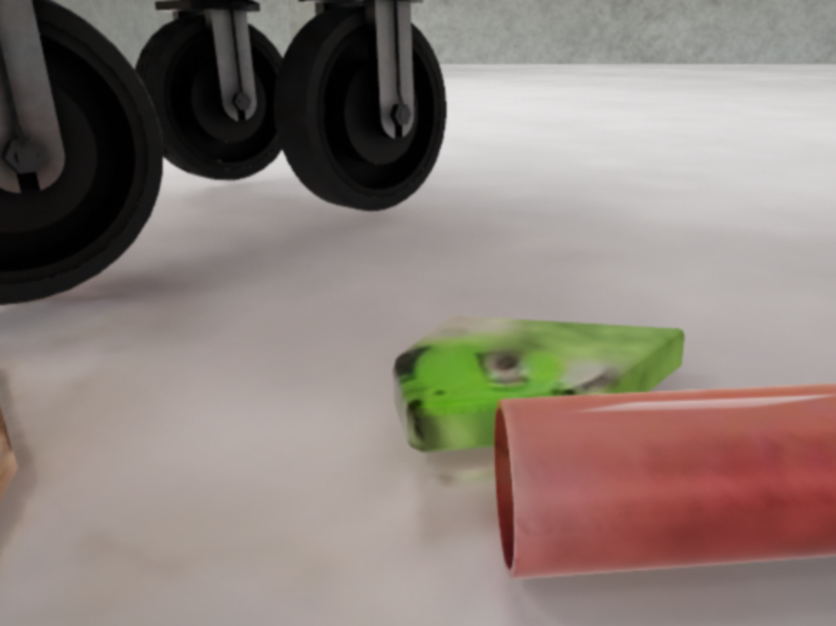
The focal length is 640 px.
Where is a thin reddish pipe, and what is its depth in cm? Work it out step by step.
Location: (806, 486)
Edges: (759, 386), (767, 560)
Size in the image = sqrt((767 - 759)^2 + (560 - 386)^2) = 174 px
Real size: about 5.1 cm
Distance from the camera = focal length * real size / size in the image = 640 * 5.1 / 174 = 18.8 cm
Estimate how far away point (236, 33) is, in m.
0.720
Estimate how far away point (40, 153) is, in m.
0.369
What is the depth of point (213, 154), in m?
0.775
